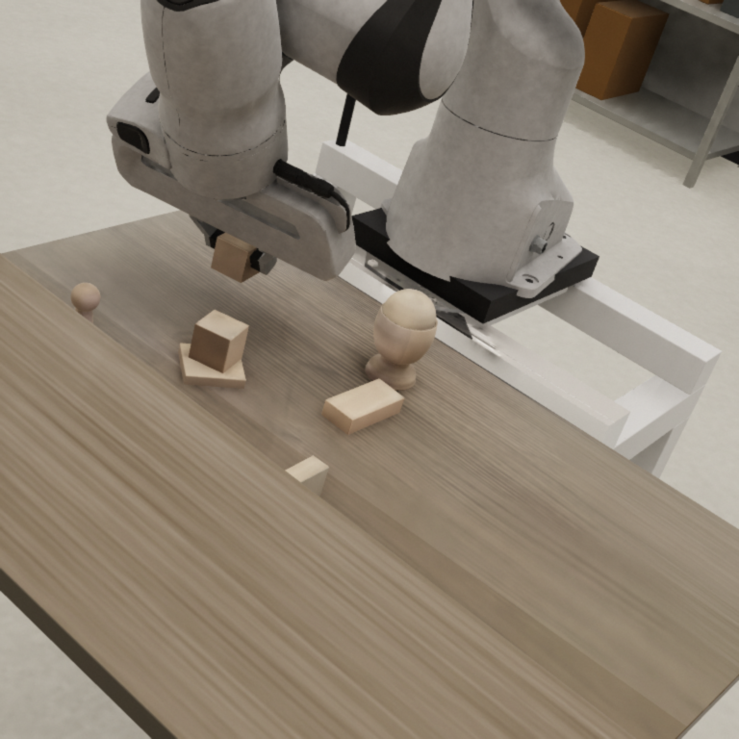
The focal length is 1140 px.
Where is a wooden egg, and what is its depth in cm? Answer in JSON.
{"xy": [412, 307], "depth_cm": 87.0}
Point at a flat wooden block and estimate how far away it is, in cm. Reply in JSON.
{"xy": [375, 401], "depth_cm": 85.7}
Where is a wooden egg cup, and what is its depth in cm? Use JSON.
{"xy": [401, 352], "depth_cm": 88.1}
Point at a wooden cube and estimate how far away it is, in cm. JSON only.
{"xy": [211, 331], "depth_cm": 83.5}
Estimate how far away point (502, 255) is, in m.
1.032
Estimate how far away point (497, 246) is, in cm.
102.8
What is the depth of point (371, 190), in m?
1.294
